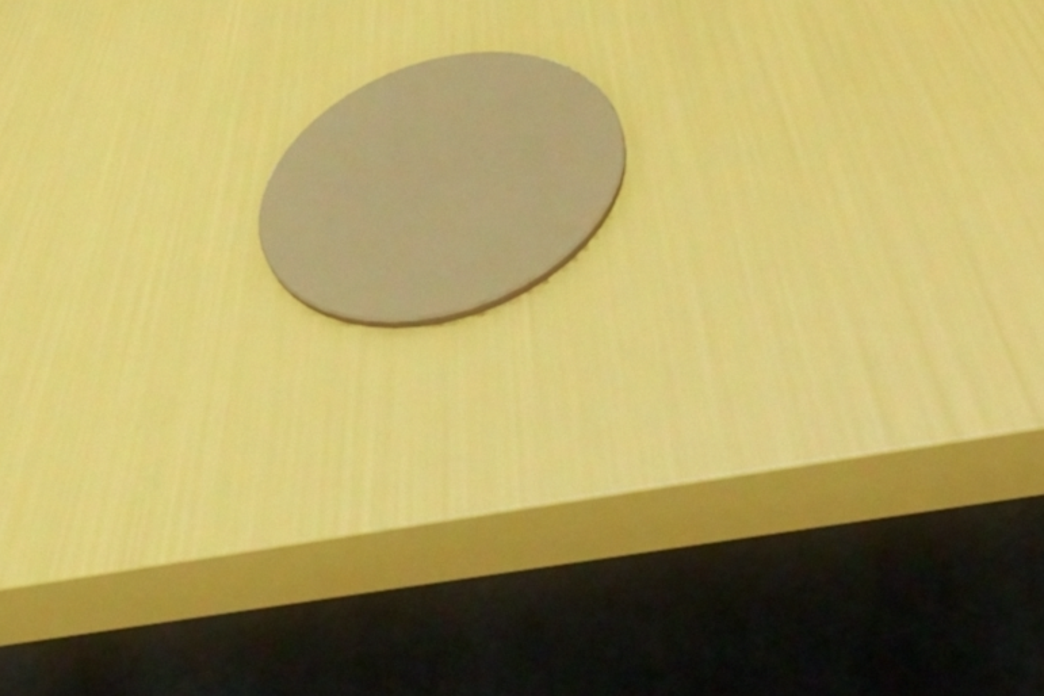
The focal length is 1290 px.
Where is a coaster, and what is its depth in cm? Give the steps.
Location: (462, 142)
Opposite edges: (264, 257), (621, 123)
Apparent span = √((621 − 264)² + (257 − 123)²) = 381 px
Real span ≈ 10.5 cm
Depth = focal length × real span ÷ apparent span = 1290 × 10.5 ÷ 381 = 35.6 cm
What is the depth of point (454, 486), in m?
0.287
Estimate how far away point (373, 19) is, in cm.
43.2
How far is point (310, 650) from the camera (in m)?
1.099
